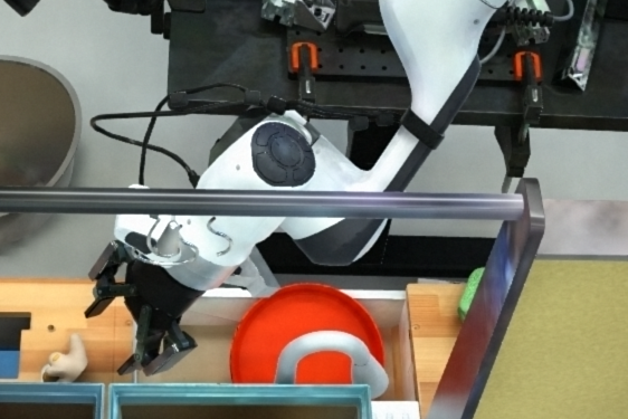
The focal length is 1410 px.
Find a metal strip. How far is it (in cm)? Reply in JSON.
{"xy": [574, 62], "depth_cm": 168.3}
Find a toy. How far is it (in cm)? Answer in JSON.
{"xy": [58, 370], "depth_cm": 155.9}
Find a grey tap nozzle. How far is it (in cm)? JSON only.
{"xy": [369, 372], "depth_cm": 142.7}
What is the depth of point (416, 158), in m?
1.361
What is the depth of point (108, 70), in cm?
260.2
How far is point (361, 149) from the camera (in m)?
2.019
